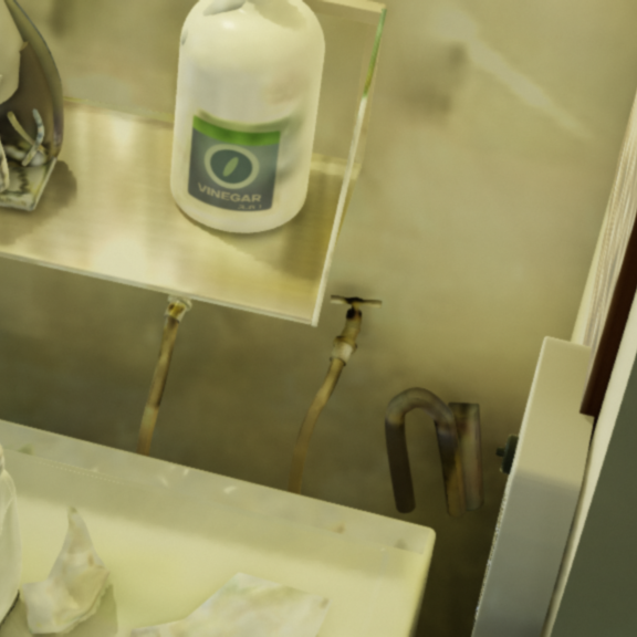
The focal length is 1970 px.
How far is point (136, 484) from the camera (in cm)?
219.2
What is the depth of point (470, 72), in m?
2.126
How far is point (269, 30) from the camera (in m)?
1.968
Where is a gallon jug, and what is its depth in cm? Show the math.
Location: (258, 49)
Opposite edges: (175, 109), (316, 119)
Apparent size = √((316 - 175)² + (119 - 109)²) = 141 px
True size ≈ 14.6 cm
Depth = focal length · true size / apparent size = 1970 · 14.6 / 141 = 204.0 cm
